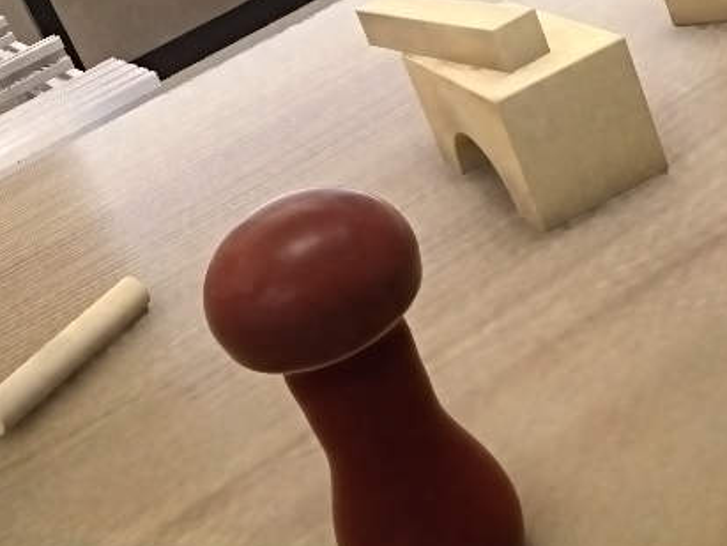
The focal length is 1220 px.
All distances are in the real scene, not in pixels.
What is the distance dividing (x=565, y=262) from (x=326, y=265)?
0.102 meters

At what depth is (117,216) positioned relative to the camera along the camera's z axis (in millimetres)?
366

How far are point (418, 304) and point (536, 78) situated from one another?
1.95 inches

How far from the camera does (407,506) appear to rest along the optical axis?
0.155m

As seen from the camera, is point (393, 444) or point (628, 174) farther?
point (628, 174)

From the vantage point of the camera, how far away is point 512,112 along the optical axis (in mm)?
234

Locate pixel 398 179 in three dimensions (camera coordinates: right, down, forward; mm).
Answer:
(9, -23, 302)

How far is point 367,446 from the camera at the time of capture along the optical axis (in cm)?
15.3

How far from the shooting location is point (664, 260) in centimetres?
21.8

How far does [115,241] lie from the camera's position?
1.137ft

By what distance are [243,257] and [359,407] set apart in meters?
0.024

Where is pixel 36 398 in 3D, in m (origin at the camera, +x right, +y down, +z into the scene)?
(-0.071, 0.027, 0.268)

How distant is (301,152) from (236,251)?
0.680 feet

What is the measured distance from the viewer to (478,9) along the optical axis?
25.4 centimetres

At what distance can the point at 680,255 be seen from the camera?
0.218 meters

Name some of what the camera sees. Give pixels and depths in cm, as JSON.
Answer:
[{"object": "rectangular wooden block", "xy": [575, 126], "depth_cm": 23.9}, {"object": "dark red knobbed peg", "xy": [352, 366], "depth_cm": 14.8}, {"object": "square wooden stick", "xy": [434, 36], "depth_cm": 26.4}]

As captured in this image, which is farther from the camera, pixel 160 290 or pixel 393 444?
pixel 160 290
